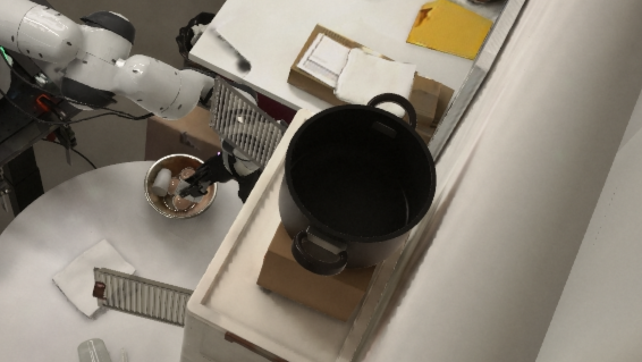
which one is more distant the black cooking pot seen at (341,158) or the brown box seen at (296,81) The brown box
which one is more distant the spot at pixel (65,304) or the yellow envelope seen at (445,22) The yellow envelope seen at (445,22)
which one is more distant the spot at pixel (250,97) or the spot at pixel (263,235) The spot at pixel (250,97)
which one is more distant the spot at pixel (288,83) or the spot at pixel (141,84) The spot at pixel (288,83)
